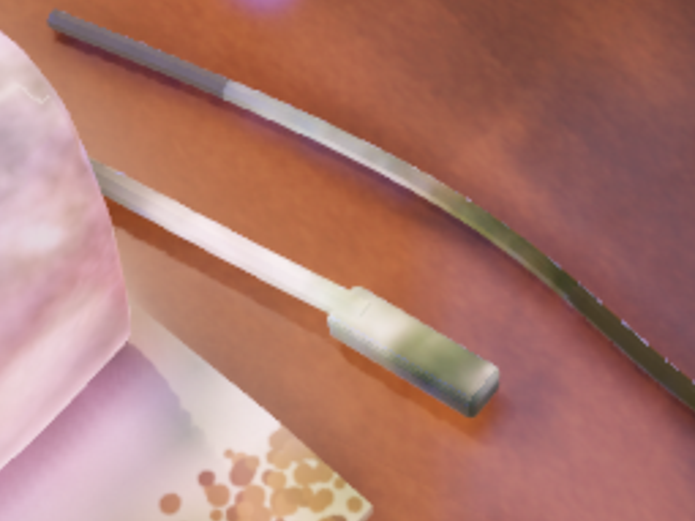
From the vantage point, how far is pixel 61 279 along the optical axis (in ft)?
0.976

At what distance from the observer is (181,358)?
13.12 inches

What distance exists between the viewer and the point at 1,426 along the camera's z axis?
310mm

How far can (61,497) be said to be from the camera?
0.325 metres

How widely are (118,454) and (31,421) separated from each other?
0.018 metres

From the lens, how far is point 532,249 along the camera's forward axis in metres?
0.354

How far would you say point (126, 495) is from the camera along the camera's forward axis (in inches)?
12.71

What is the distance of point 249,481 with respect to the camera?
32.0cm

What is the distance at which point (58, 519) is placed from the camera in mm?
323

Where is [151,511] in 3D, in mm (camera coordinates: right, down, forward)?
(-34, 43, 321)

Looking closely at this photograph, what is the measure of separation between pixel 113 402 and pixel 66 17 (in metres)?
0.099

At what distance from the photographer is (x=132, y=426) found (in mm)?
329

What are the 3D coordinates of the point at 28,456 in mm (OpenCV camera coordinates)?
(-56, 35, 329)

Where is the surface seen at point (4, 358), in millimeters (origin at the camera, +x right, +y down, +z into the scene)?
(-54, 16, 295)
